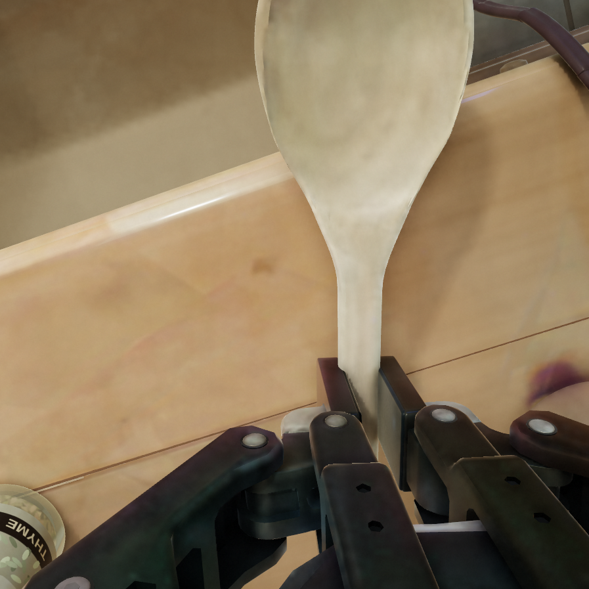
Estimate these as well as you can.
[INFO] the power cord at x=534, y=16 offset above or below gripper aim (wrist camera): up: 0.111 m
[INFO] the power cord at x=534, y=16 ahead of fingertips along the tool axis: 0.042 m
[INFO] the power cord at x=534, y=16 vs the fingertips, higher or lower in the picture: higher
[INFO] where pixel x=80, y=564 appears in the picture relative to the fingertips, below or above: below
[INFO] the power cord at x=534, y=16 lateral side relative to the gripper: right
